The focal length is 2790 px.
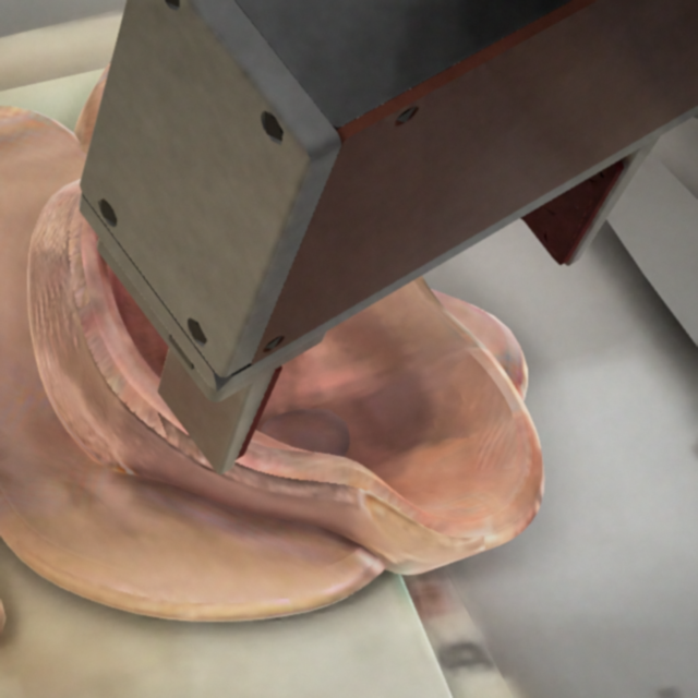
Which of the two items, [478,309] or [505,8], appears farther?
[478,309]

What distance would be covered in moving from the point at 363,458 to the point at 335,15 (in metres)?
0.253

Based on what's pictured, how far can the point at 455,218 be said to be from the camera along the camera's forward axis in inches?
18.84

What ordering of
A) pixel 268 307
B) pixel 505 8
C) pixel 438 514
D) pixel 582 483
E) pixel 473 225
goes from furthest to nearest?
pixel 582 483 > pixel 438 514 > pixel 473 225 > pixel 268 307 > pixel 505 8

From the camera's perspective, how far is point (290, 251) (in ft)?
1.428

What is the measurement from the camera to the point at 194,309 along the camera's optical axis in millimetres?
466

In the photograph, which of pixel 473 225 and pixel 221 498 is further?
pixel 221 498

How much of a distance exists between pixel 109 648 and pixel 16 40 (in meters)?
0.222

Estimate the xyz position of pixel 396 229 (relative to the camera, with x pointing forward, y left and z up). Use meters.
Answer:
(0.462, -0.008, 0.020)

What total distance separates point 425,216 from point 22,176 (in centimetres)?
26.5

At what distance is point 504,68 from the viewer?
427 mm

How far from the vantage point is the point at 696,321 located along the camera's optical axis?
0.703 m

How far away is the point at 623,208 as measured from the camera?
73.0 cm

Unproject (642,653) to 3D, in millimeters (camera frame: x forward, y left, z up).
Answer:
(647, -68, -71)

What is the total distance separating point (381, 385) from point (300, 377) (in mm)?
22

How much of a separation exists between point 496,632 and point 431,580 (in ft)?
0.067

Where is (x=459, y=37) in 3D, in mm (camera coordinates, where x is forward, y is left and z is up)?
(420, -17, 47)

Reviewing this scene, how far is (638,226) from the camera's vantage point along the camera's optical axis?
72.6 centimetres

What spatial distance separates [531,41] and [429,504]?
22.4 centimetres

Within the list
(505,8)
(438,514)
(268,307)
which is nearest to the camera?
(505,8)

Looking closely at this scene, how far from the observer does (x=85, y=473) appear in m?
0.653

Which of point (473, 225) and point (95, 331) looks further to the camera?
point (95, 331)

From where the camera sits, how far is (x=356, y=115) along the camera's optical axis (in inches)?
16.12
